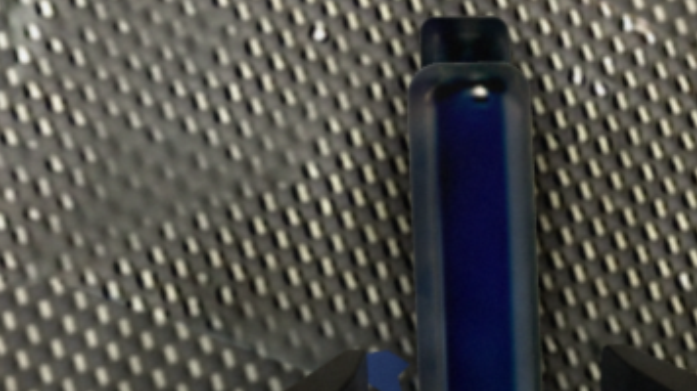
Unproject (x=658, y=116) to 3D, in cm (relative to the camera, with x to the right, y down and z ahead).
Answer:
(8.0, -2.0, 12.7)

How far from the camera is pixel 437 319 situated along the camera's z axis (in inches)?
4.42

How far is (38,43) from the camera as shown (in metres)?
0.149

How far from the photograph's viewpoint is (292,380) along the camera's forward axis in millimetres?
130

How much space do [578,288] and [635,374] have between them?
4.5 centimetres

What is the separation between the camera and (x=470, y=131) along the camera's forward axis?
117 millimetres

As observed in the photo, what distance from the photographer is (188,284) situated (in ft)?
0.447

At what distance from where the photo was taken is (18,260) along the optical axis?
142 mm

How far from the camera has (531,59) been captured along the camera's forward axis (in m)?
0.133

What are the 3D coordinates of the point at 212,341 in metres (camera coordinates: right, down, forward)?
(-0.031, 0.036, 0.134)

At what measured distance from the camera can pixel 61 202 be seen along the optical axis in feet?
0.468

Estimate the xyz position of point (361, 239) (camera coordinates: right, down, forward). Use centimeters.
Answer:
(0.5, 1.1, 13.2)

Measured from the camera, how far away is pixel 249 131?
5.49 inches
